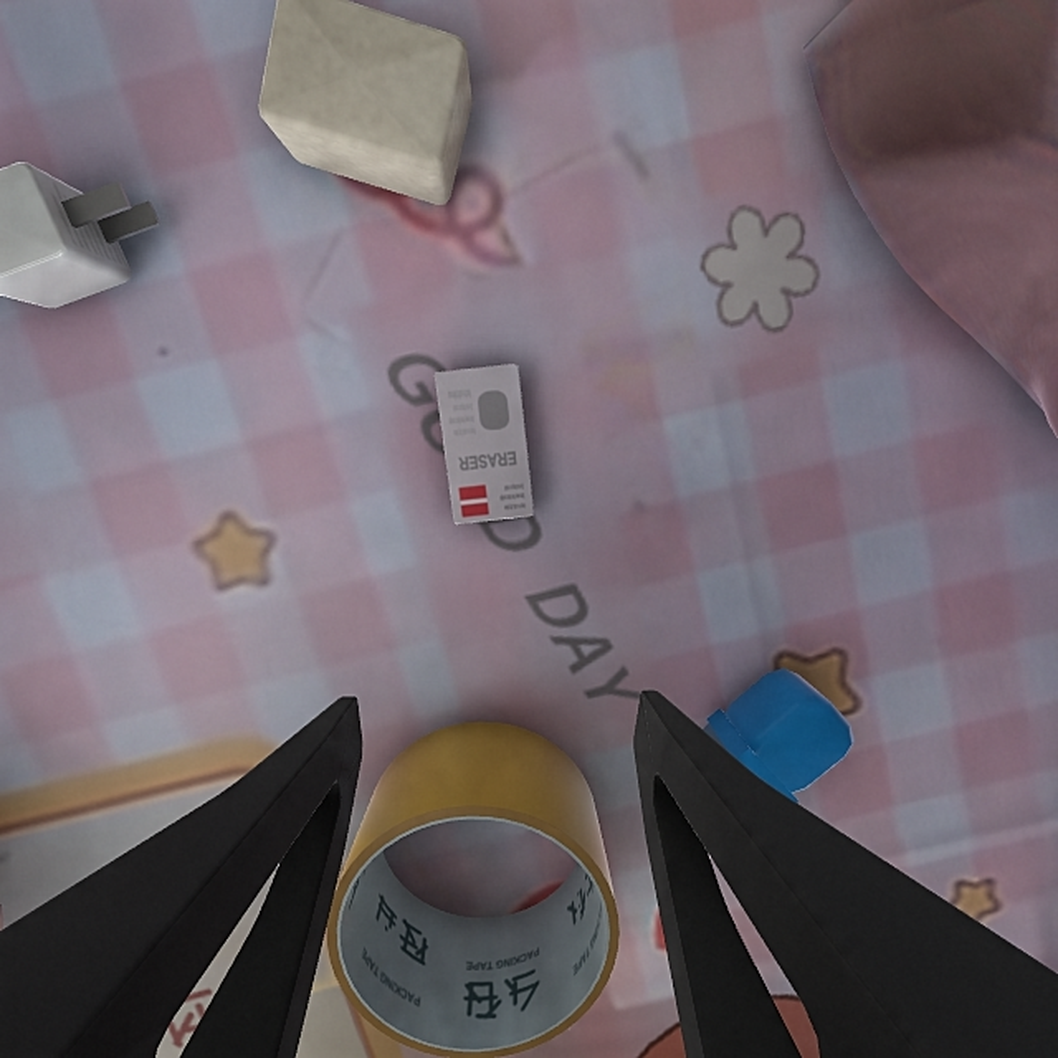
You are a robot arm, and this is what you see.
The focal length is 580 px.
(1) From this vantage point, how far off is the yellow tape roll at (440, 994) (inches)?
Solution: 7.2 in.
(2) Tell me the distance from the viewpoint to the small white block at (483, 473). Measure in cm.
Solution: 17.6 cm.
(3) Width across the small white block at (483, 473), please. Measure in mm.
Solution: 25 mm.
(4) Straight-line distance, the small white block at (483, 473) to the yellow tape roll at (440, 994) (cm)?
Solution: 16.6 cm.
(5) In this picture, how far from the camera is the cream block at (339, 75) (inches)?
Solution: 5.6 in.
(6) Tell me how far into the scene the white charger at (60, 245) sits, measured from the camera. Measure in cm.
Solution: 14.8 cm.
